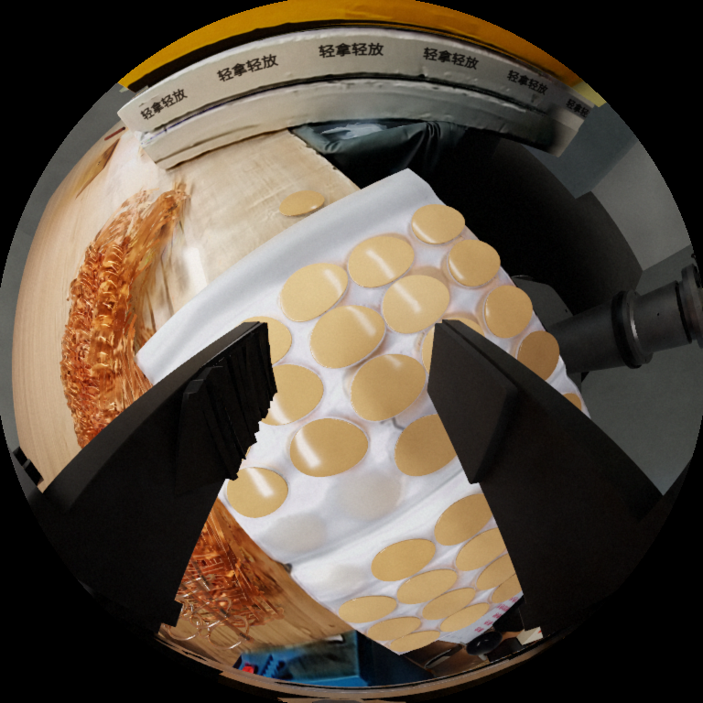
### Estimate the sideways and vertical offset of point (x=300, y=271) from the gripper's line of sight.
Left by 3.5 cm and up by 2.6 cm

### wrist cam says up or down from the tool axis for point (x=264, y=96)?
Up

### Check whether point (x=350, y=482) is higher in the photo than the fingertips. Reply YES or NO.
NO

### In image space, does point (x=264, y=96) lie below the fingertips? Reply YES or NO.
NO

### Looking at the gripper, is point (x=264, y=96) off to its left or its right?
Left

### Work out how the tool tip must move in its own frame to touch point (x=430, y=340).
Right by 5.0 cm, down by 1.5 cm and forward by 6.4 cm

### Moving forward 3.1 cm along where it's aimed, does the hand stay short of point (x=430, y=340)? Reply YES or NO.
YES

